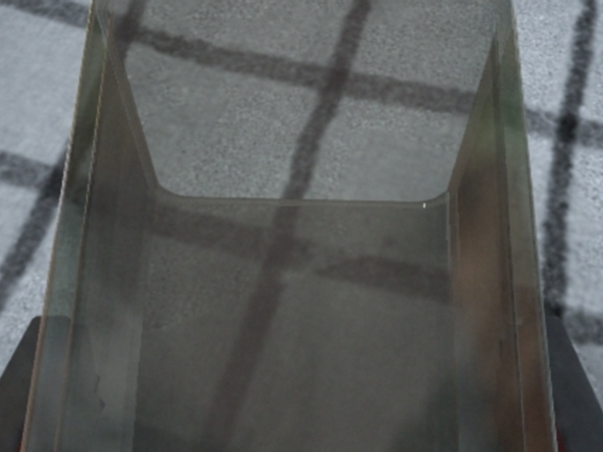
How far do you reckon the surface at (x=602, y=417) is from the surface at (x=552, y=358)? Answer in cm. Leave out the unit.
1.1
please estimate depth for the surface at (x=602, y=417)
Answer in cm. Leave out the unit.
9.4
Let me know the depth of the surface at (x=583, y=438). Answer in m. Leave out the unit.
0.092
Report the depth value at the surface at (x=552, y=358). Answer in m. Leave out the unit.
0.103
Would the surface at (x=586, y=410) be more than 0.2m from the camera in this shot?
no
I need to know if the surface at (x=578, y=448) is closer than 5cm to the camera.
no
